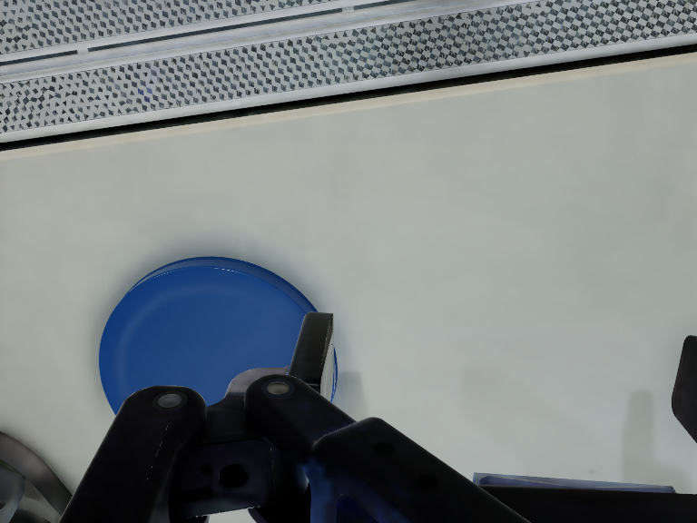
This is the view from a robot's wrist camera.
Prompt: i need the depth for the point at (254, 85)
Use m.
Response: roughly 0.345 meters

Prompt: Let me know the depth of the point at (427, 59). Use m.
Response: roughly 0.335 meters

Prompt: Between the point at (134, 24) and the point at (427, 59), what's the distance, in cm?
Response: roughly 16.0 centimeters

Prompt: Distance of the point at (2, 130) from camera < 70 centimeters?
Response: yes

